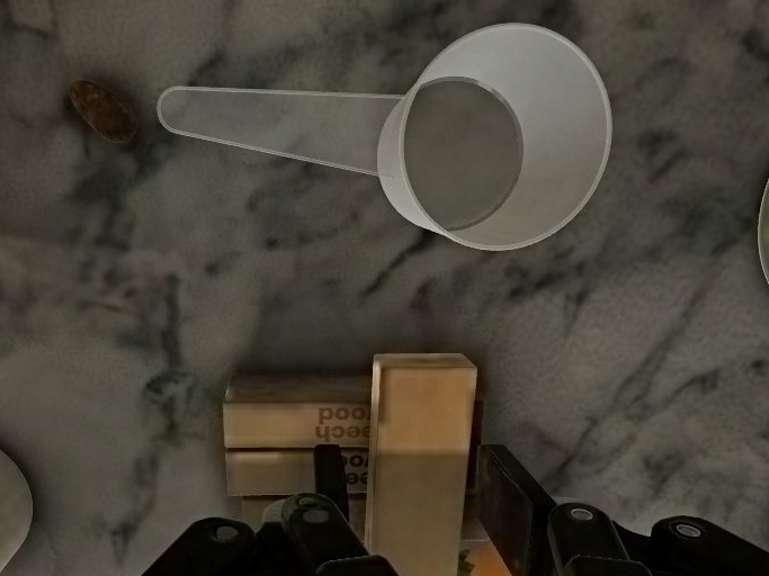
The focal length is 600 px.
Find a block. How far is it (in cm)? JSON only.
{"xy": [437, 392], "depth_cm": 15.4}
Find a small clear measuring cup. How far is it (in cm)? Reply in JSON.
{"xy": [510, 149], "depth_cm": 17.5}
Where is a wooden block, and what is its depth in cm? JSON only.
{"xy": [266, 405], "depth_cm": 17.0}
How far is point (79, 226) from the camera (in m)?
0.18
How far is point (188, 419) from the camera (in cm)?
19.8
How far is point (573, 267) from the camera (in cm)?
18.7
